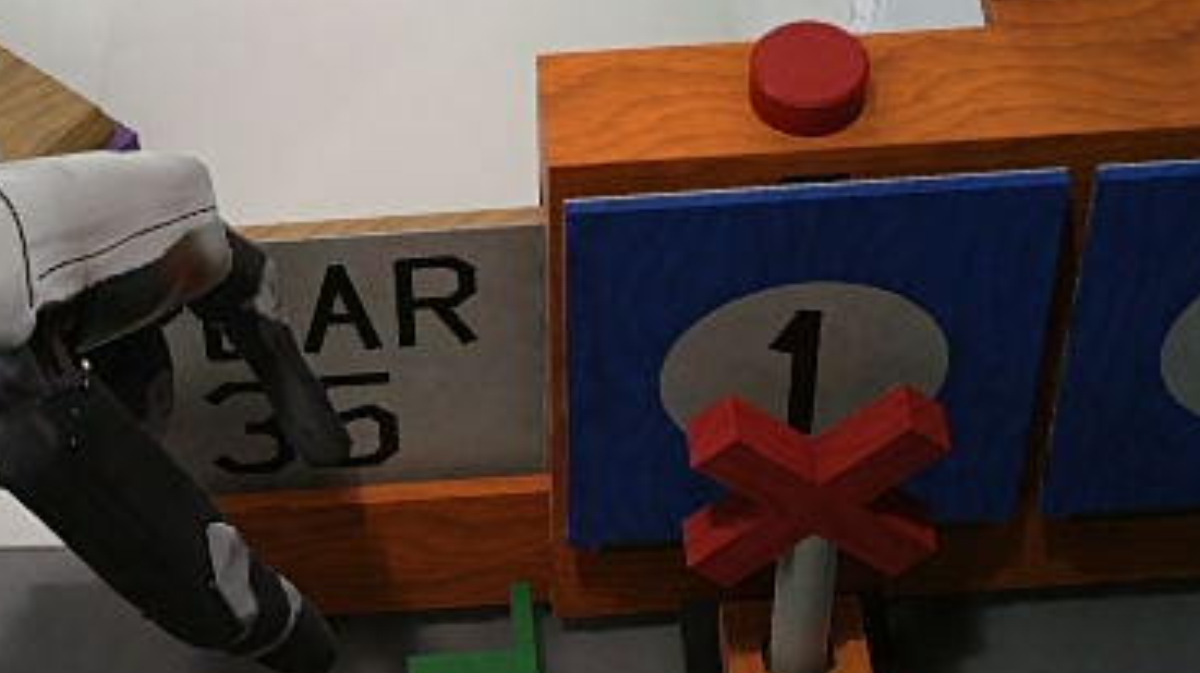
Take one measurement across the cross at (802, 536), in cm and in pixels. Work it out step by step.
True size ≈ 5.4 cm
Opposite edges: (684, 546), (931, 527)
Size in pixels = sqrt((931 - 684)^2 + (546 - 527)^2) = 248 px
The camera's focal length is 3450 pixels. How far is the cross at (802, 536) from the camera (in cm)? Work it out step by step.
Distance from the camera = focal length * true size / size in pixels = 3450 * 5.4 / 248 = 75.1 cm
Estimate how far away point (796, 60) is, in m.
0.692
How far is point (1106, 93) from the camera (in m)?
0.698
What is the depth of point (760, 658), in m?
0.785
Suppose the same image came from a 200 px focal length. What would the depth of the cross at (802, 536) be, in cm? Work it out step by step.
Distance from the camera = focal length * true size / size in pixels = 200 * 5.4 / 248 = 4.4 cm
